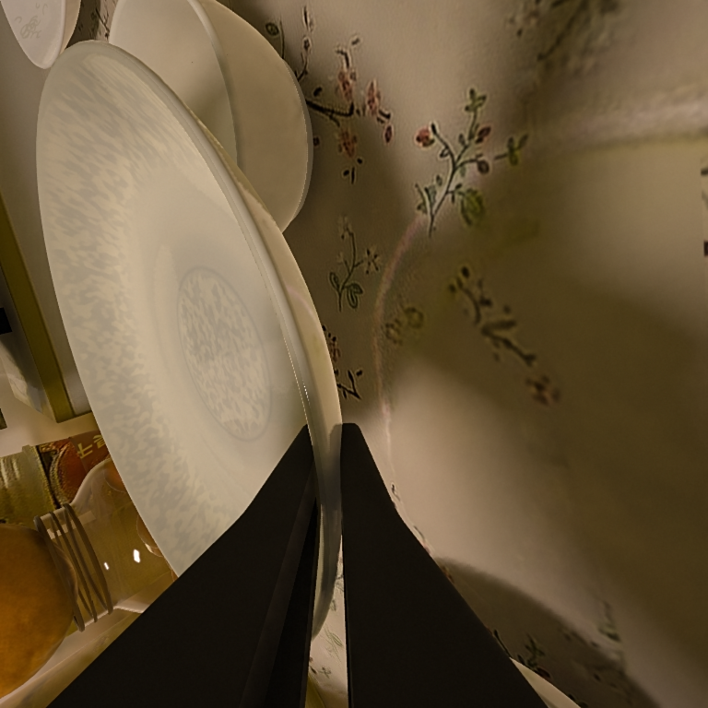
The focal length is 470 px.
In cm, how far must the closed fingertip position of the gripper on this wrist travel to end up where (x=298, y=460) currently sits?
2.2

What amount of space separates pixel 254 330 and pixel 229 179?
62mm

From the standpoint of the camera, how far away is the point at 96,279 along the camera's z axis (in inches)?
7.29

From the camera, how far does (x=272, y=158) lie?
0.157 m

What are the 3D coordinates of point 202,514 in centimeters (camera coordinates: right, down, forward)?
(-5.9, 6.3, 18.1)

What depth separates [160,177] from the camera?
0.139 metres

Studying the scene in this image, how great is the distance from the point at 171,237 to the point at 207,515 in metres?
0.104

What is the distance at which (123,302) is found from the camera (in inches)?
7.44

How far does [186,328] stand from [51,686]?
31.9 centimetres

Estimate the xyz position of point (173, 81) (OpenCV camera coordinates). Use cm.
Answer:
(-8.0, -12.1, 20.6)

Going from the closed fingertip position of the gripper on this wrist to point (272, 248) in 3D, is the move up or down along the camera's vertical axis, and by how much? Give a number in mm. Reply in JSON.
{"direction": "up", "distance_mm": 37}

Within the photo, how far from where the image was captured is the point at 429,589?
0.051 meters

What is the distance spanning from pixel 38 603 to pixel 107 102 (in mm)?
273

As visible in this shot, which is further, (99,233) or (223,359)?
(99,233)

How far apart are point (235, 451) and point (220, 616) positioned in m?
0.123

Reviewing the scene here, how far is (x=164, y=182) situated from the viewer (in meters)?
0.140

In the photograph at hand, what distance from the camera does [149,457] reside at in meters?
0.198

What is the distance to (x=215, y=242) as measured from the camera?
134mm

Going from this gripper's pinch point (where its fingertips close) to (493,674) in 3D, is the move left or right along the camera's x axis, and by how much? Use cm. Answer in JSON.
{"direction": "right", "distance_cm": 1.7}

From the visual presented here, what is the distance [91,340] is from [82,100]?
10.3 centimetres

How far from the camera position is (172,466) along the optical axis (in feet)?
0.636

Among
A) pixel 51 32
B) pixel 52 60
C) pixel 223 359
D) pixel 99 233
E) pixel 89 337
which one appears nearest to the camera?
pixel 223 359

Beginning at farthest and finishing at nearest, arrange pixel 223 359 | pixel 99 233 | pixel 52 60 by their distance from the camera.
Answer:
pixel 52 60 → pixel 99 233 → pixel 223 359

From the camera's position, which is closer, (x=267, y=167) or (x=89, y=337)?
(x=267, y=167)

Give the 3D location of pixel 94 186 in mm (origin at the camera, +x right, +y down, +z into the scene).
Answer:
(-88, -56, 157)

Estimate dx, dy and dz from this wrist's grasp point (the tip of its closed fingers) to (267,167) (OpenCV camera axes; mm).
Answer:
(-24, -82, 55)

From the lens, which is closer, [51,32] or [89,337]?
[89,337]
